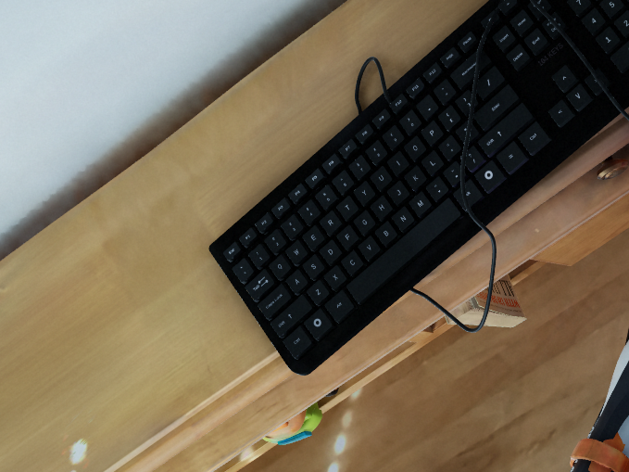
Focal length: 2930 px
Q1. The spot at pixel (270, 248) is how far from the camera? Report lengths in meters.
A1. around 2.37 meters

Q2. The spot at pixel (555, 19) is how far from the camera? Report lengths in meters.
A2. around 2.25 meters

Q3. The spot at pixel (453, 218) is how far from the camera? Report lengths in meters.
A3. around 2.29 meters

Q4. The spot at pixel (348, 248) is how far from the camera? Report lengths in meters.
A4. around 2.33 meters

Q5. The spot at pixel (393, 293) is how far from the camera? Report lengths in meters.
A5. around 2.32 meters

